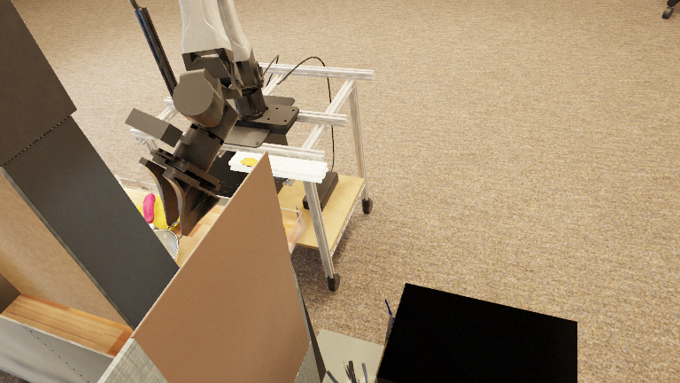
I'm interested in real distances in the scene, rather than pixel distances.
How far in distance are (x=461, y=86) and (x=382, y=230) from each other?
35.26 inches

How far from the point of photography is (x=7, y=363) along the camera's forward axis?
1061 mm

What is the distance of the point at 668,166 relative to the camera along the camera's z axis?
4.758 feet

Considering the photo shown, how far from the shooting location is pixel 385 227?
140.7 cm

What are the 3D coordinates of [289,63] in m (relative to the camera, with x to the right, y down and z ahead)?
(-0.260, -0.665, 2.321)

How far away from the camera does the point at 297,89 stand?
210.9cm

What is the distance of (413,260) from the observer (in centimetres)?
130.1

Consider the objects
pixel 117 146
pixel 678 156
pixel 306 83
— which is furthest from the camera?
pixel 306 83

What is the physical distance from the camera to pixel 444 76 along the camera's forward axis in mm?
2032

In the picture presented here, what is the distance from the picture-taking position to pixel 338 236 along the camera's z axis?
1.193 metres

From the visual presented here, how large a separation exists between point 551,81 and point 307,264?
1333 mm

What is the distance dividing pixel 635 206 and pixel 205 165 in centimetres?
128.5

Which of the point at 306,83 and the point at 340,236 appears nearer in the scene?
the point at 340,236

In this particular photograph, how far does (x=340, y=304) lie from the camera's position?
4.009 ft

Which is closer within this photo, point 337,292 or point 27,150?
point 27,150

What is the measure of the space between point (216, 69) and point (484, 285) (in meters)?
0.899

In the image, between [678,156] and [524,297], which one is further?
[678,156]

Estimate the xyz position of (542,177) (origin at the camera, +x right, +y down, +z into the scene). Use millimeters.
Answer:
(672, -46, 1483)

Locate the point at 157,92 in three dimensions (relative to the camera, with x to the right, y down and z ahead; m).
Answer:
(-0.928, -0.501, 2.265)

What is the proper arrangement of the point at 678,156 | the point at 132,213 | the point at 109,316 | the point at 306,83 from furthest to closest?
the point at 306,83 → the point at 678,156 → the point at 109,316 → the point at 132,213

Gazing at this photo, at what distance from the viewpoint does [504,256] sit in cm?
127.1

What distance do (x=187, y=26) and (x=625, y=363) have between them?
114.0cm

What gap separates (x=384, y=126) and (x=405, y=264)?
700 mm
